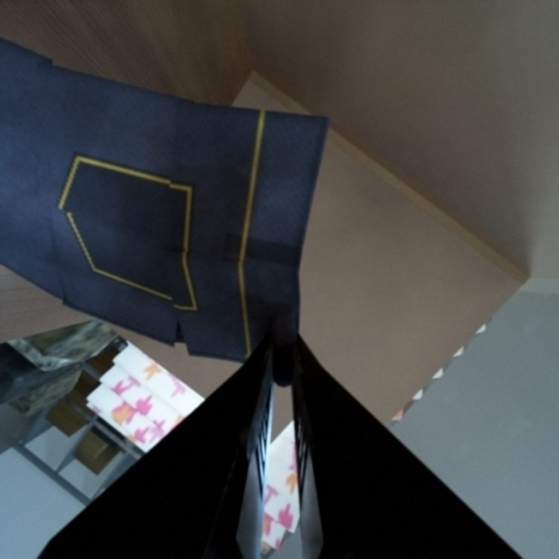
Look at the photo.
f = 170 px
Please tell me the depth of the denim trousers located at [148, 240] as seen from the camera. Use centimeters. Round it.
About 10 cm.
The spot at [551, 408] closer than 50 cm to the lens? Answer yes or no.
No.
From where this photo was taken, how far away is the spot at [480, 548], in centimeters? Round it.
About 2 cm.
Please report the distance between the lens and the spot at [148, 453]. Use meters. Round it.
About 0.03 m.
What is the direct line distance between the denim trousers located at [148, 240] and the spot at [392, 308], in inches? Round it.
About 19 in.
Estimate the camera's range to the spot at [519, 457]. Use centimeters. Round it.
About 98 cm.
